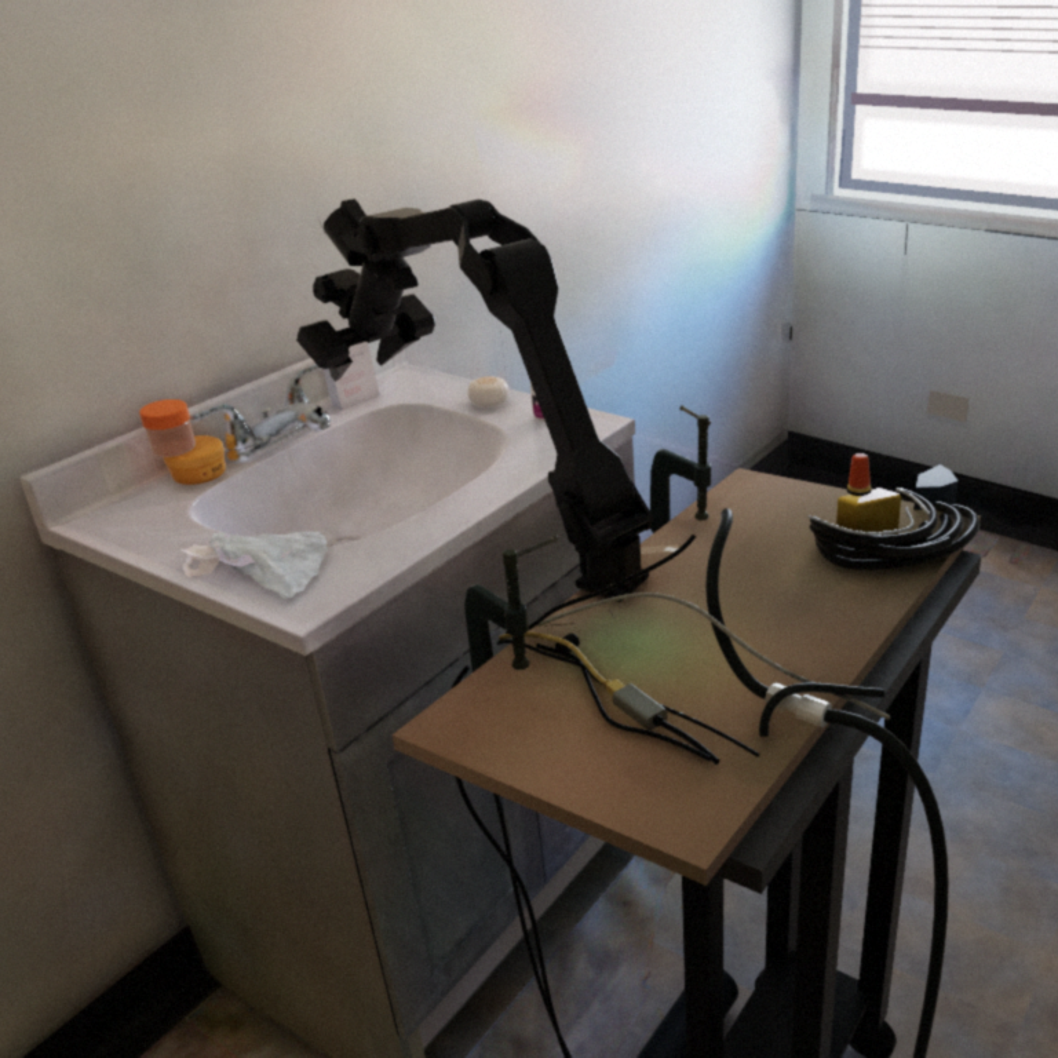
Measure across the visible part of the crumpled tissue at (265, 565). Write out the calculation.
True size ≈ 16.1 cm
Edge pixels: (183, 567), (319, 564)
Apparent size = √((319 - 183)² + (567 - 564)²) = 136 px
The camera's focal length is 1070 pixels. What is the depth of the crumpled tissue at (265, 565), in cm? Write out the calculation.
Depth = focal length × true size / apparent size = 1070 × 16.1 / 136 = 126.7 cm
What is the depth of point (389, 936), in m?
1.34
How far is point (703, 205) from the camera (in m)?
2.44
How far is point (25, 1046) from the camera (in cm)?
149.1
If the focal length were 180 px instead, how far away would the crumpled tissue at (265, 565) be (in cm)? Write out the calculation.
Depth = focal length × true size / apparent size = 180 × 16.1 / 136 = 21.3 cm
